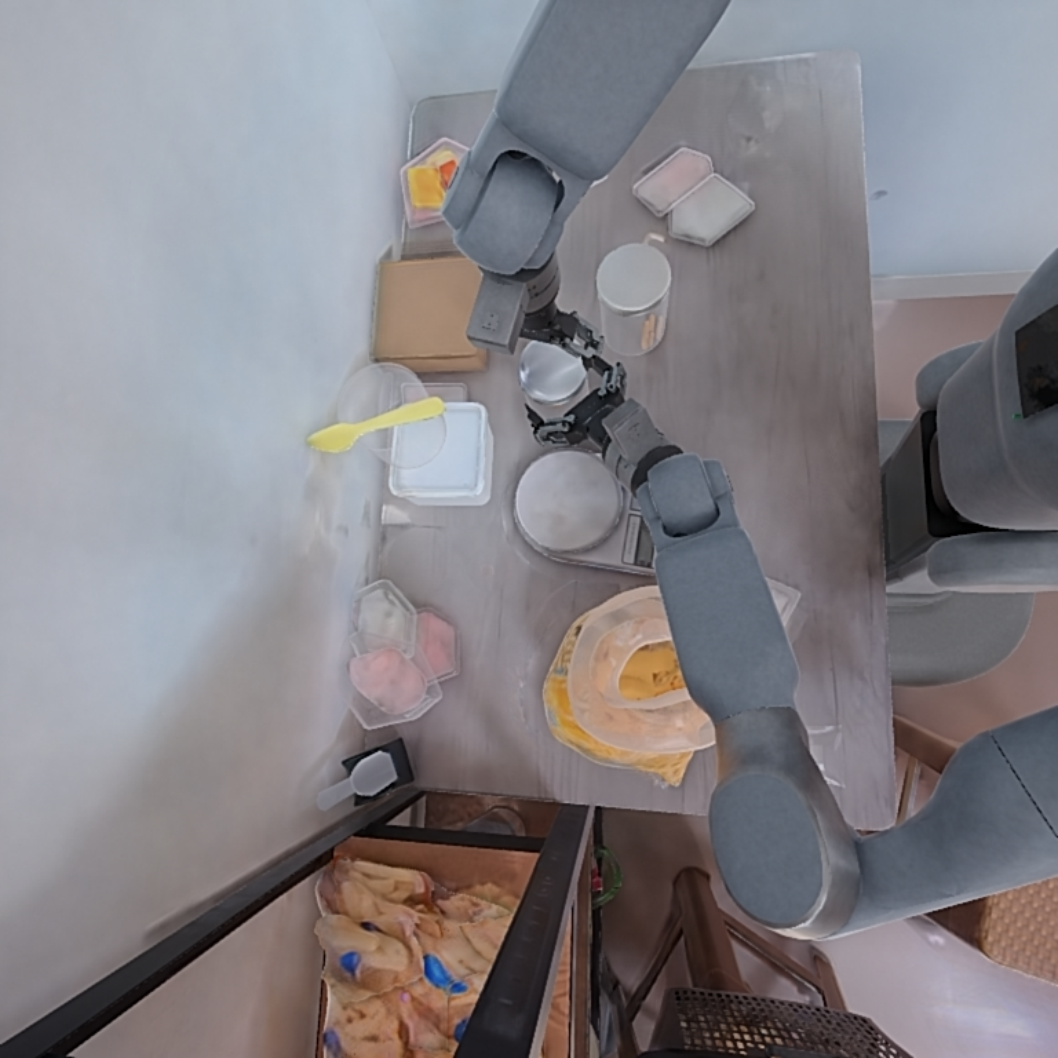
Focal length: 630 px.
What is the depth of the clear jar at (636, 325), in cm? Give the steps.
Actual span ≈ 8.6 cm
Edge pixels: (602, 330), (665, 321)
Apparent span = √((665 - 602)² + (330 - 321)²) = 64 px
Depth = focal length · actual span / apparent span = 630 · 8.6 / 64 = 84.7 cm
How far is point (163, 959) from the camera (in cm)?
45.6
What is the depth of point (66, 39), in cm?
43.3
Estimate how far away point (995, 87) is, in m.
1.01
